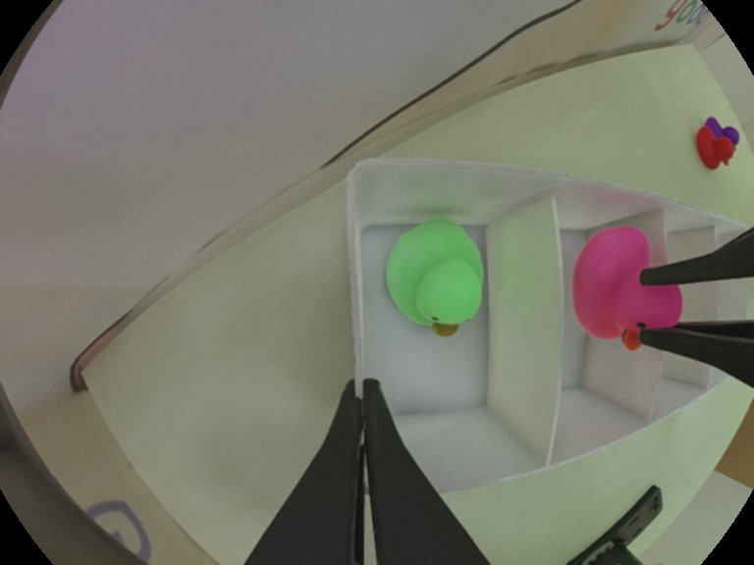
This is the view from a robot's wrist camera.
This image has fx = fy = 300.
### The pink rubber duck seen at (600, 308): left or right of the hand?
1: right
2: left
1

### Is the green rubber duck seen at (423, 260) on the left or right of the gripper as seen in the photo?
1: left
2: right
2

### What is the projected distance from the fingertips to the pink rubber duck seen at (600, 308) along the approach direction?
9 mm

